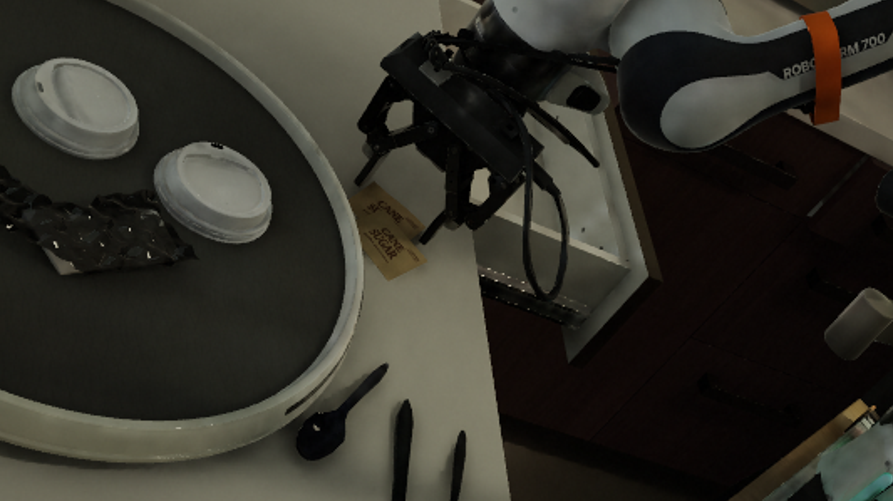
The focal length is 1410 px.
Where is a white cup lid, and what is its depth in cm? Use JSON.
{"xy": [87, 111], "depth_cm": 100.2}
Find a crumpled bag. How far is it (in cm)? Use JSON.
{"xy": [91, 228], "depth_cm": 92.8}
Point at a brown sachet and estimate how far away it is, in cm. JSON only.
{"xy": [406, 218], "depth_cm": 120.2}
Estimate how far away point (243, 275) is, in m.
1.005
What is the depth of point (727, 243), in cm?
219.7
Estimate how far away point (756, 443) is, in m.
2.530
